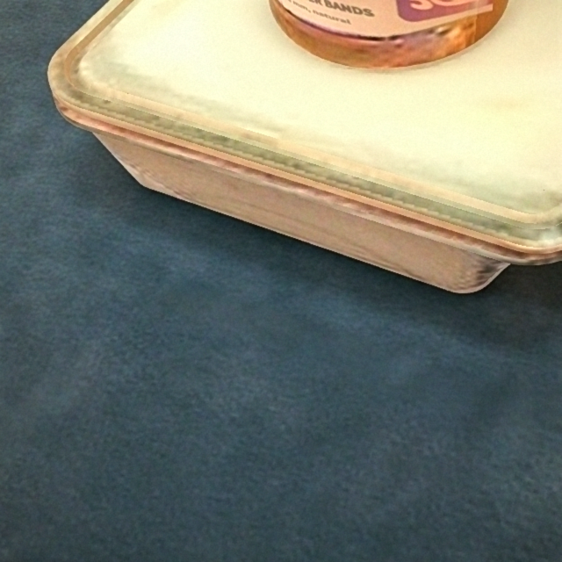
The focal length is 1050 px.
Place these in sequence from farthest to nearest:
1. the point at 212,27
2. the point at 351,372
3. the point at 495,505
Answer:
the point at 212,27 > the point at 351,372 > the point at 495,505

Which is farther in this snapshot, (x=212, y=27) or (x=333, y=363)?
(x=212, y=27)

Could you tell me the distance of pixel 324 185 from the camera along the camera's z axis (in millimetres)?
331

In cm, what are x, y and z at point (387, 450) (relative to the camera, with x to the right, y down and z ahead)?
(3.4, 5.4, 33.2)

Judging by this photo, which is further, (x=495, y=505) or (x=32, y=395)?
(x=32, y=395)

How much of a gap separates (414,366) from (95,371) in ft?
0.357

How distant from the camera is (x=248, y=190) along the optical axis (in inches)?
14.42

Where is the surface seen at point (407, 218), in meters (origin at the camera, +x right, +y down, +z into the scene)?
(0.039, -0.020, 0.327)

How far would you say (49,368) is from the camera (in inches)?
14.22

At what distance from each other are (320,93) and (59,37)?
16.4 centimetres

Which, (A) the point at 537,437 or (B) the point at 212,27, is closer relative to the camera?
(A) the point at 537,437

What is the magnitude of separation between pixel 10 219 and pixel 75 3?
127 mm

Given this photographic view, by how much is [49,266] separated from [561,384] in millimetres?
187

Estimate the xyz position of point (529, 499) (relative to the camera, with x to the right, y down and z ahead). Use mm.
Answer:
(76, 66, 318)

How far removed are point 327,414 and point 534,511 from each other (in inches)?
2.81

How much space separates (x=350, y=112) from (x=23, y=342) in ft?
0.458

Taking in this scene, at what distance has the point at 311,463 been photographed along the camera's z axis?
0.332m

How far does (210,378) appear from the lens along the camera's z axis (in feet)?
1.159

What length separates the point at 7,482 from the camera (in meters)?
0.337

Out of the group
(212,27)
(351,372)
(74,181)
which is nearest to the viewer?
(351,372)

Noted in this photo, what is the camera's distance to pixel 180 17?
0.382 metres

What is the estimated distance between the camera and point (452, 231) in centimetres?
32.2

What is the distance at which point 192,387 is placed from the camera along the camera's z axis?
1.154 ft
